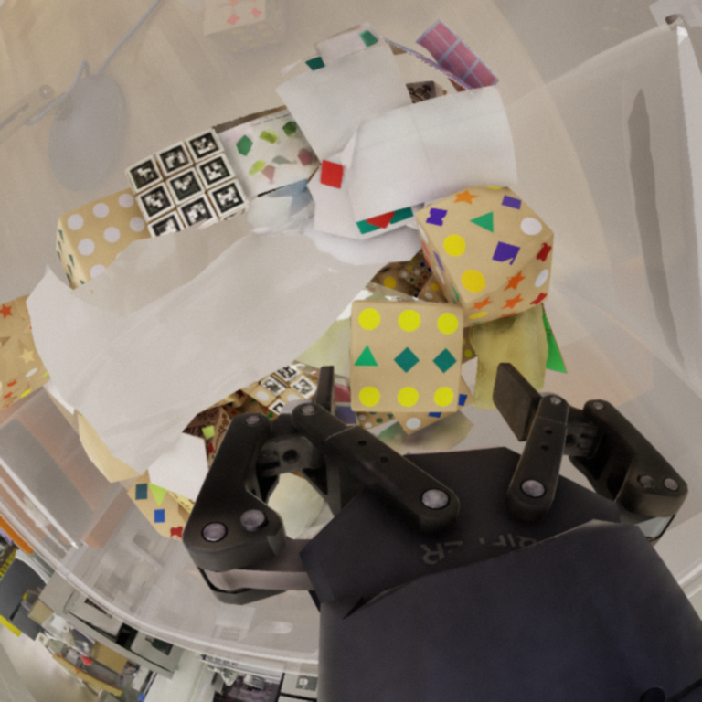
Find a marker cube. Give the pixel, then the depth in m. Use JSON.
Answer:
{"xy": [159, 186], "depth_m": 0.155}

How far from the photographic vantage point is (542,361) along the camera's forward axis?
0.624ft

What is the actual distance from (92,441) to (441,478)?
0.800ft

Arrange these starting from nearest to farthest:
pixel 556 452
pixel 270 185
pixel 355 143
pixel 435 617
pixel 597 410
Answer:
pixel 435 617 → pixel 556 452 → pixel 597 410 → pixel 355 143 → pixel 270 185

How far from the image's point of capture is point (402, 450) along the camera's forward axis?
0.251m

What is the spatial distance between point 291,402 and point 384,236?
13.0 centimetres

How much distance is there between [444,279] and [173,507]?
10.37 inches

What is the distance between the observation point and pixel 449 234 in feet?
0.531

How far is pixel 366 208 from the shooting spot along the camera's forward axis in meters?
0.188

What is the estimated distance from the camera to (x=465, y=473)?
8.7 centimetres

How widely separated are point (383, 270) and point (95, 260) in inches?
8.30

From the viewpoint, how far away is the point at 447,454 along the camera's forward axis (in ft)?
0.315

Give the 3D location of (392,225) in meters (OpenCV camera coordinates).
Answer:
(0.025, -0.076, 0.200)

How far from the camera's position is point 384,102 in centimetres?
14.0

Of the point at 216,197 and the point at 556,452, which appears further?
the point at 216,197

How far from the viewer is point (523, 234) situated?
0.481 feet

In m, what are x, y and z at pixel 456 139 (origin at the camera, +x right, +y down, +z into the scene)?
(0.054, -0.108, 0.150)

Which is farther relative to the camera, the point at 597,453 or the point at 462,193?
the point at 462,193
